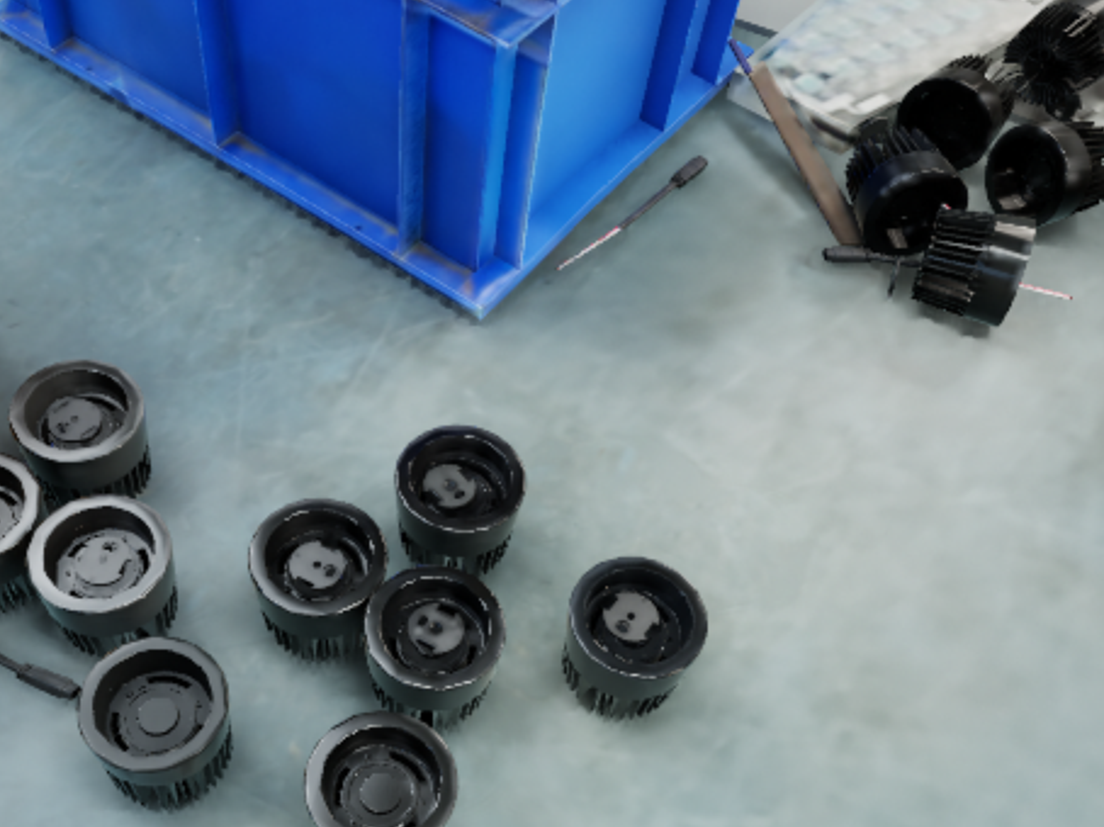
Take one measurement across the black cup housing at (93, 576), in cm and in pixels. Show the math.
Physical size ≈ 5.7 cm
Edge pixels: (39, 597), (172, 548)
Size in the image = √((172 - 39)² + (597 - 548)²) = 142 px
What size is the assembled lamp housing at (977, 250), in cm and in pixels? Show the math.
Physical size ≈ 5.5 cm
Edge pixels: (956, 313), (990, 214)
Size in the image = √((990 - 956)² + (313 - 214)²) = 105 px
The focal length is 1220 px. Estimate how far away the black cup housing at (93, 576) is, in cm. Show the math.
Depth = focal length · physical size / size in the image = 1220 · 5.7 / 142 = 49.0 cm
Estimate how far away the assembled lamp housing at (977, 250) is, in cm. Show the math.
Depth = focal length · physical size / size in the image = 1220 · 5.5 / 105 = 63.9 cm
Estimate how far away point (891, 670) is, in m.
0.576
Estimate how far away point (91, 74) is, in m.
0.735
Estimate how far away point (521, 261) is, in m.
0.669
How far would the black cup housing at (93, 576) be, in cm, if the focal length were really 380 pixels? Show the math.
Depth = focal length · physical size / size in the image = 380 · 5.7 / 142 = 15.3 cm
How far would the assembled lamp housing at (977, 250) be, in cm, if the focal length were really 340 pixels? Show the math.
Depth = focal length · physical size / size in the image = 340 · 5.5 / 105 = 17.8 cm
